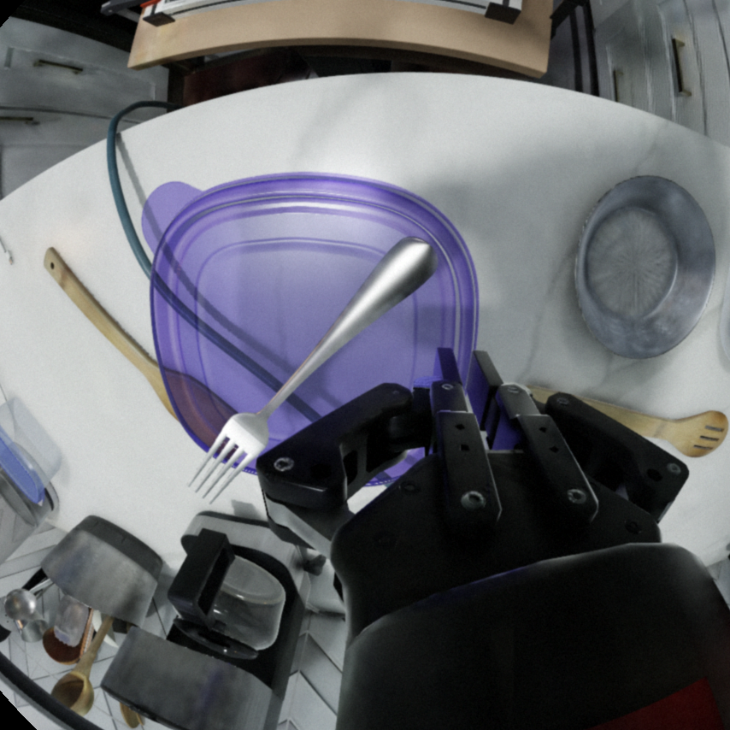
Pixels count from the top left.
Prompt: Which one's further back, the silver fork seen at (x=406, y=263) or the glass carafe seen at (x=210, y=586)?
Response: The glass carafe

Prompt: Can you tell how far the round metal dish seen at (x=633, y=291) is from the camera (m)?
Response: 0.209 meters

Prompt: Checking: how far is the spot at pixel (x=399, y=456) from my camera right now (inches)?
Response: 4.8 inches

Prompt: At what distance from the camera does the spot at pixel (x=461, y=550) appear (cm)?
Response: 6.3 centimeters

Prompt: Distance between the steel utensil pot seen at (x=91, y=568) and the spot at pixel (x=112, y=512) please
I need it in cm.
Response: 10.1 centimeters

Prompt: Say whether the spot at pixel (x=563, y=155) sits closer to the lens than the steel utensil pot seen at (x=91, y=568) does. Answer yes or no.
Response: Yes

